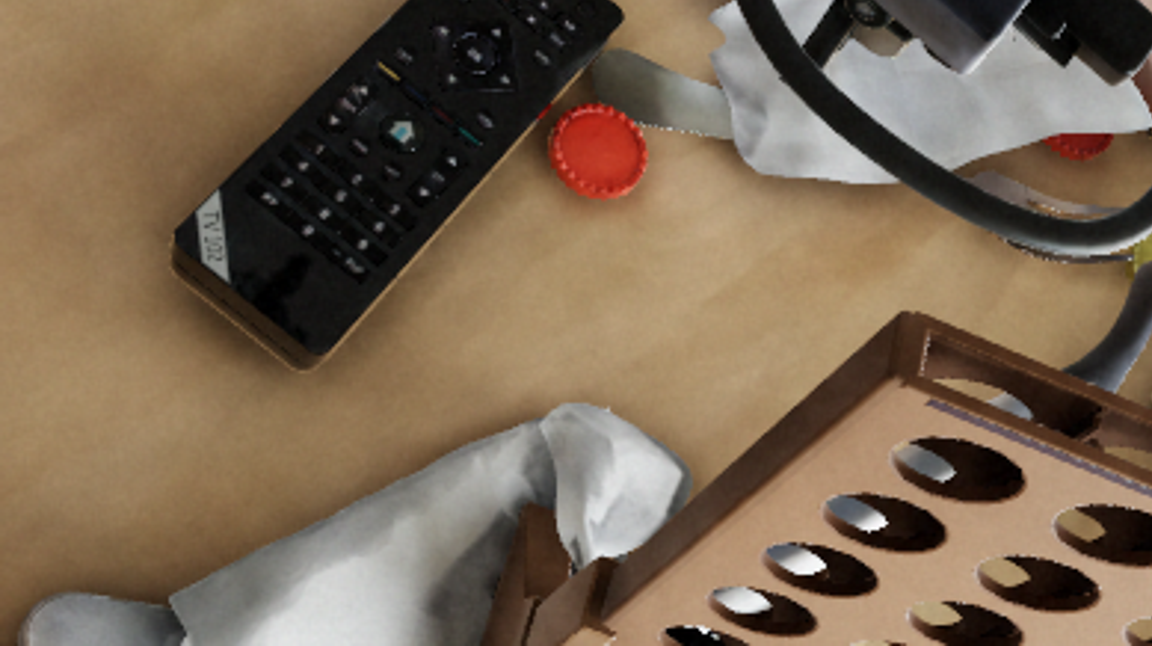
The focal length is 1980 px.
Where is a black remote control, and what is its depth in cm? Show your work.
Location: (501, 40)
Edge pixels: (328, 80), (464, 201)
Apparent span = √((464 − 328)² + (201 − 80)²) = 182 px
Physical span ≈ 5.4 cm
Depth = focal length × physical span / apparent span = 1980 × 5.4 / 182 = 58.7 cm
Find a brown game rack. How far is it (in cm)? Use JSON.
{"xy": [801, 460], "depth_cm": 37.9}
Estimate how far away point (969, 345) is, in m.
0.355
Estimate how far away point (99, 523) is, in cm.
52.2
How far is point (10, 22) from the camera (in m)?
0.581
